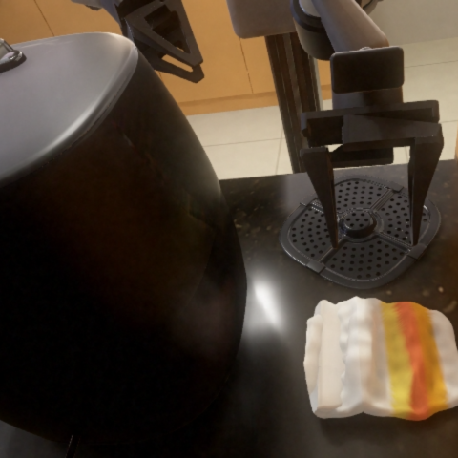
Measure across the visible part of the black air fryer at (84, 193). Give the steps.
True size ≈ 29.1 cm
Edge pixels: (84, 32), (84, 444)
Size in the image = 444 − 32 = 412 px
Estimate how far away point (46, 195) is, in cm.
21.0
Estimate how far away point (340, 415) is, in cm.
34.1
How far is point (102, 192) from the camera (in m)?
0.23
